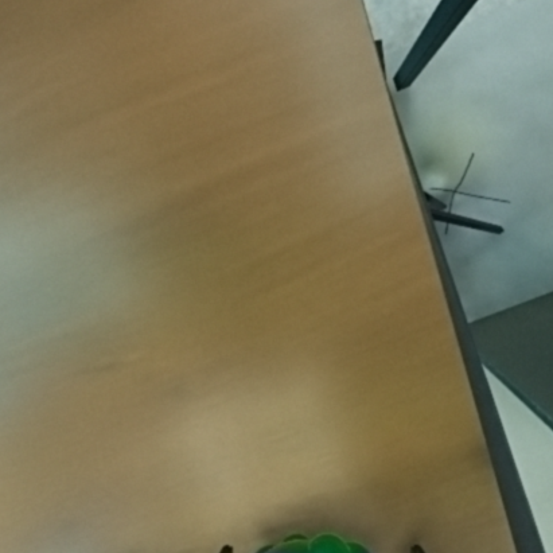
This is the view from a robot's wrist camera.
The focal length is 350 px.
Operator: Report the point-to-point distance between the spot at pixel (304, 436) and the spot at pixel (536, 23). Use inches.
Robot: 39.0 inches
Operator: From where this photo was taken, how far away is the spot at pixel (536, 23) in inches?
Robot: 26.8 inches
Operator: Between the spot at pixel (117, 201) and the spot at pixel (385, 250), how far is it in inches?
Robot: 2.8 inches
